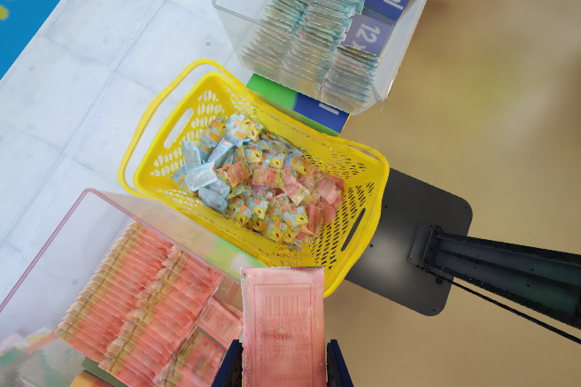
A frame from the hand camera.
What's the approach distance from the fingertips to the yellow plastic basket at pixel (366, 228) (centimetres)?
The yellow plastic basket at pixel (366, 228): 30.8 centimetres.

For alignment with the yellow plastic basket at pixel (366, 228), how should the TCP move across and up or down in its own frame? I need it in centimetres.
You'd move 14.9 centimetres to the right and 2.4 centimetres up.

